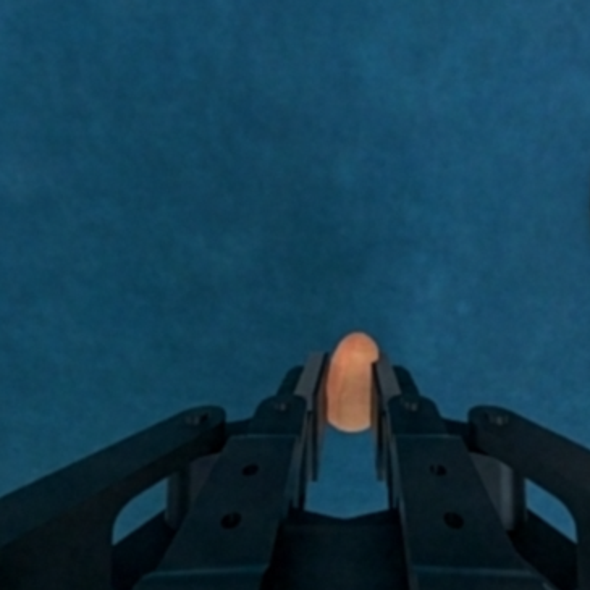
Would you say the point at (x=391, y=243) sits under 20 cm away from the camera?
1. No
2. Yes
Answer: 2
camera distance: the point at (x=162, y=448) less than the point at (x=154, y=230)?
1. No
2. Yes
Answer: 2
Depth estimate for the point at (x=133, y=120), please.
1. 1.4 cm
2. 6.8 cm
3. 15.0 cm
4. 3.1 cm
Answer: 3
